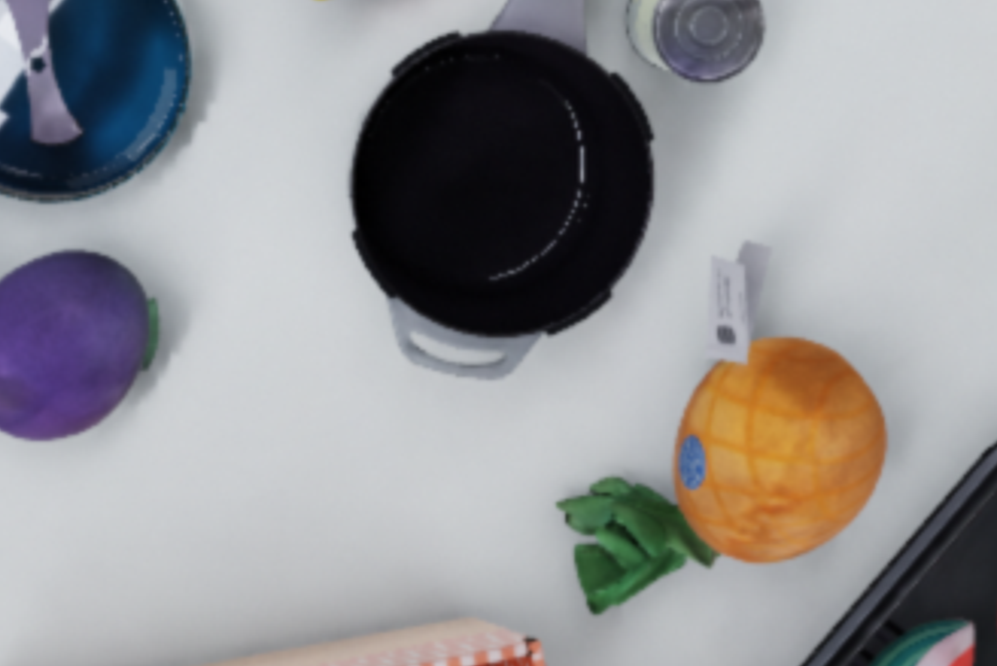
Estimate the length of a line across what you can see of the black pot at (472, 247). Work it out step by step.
Real span: about 10.7 cm
Edge pixels: (349, 138), (634, 96)
Apparent span = sqrt((634 - 349)^2 + (138 - 96)^2) = 288 px
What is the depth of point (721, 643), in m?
0.73
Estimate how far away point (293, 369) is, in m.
0.70
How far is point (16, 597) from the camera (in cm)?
70.6
